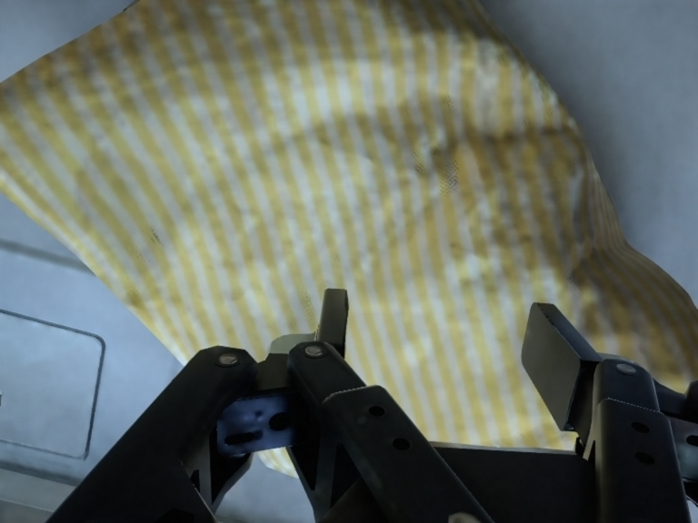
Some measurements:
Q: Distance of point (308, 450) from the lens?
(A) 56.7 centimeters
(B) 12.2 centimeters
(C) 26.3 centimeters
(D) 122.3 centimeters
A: B
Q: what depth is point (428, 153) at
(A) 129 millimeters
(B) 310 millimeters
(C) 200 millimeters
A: C
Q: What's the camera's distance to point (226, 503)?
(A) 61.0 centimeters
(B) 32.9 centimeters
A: B
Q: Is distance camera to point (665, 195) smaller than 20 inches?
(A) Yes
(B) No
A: A
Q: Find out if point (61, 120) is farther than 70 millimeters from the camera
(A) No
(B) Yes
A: B
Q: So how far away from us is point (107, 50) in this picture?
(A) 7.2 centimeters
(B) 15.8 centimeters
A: B
